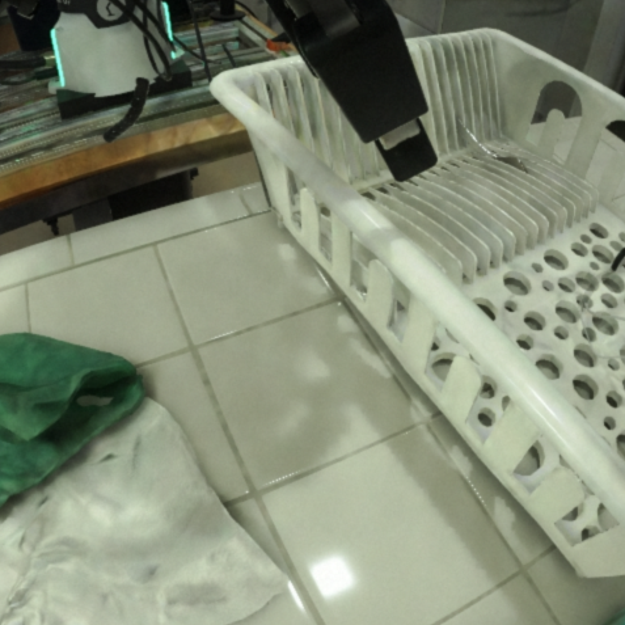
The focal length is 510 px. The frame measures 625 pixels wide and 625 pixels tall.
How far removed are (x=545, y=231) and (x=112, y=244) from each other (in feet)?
1.170

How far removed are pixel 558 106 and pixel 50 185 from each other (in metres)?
1.791

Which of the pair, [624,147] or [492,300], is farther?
[624,147]

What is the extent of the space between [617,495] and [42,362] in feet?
1.098

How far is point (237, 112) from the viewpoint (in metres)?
0.322

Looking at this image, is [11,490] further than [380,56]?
Yes

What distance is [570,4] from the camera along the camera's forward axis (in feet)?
4.576

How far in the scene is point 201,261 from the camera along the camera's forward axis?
0.385m

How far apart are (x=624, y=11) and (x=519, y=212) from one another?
1.462 metres

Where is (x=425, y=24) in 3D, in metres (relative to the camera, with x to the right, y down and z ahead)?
(0.344, -0.852, 1.322)

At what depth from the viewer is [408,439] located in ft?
0.979

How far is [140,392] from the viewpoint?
29.9cm

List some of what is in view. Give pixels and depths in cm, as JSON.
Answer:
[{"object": "white dish rack", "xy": [486, 219], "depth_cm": 37.8}]

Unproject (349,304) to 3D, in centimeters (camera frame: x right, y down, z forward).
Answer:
(2.6, -0.6, 36.5)

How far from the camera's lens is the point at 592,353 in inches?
13.03

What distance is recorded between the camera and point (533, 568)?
0.246 metres

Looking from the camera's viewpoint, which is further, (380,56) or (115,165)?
(115,165)

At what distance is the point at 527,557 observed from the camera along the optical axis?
0.821 feet
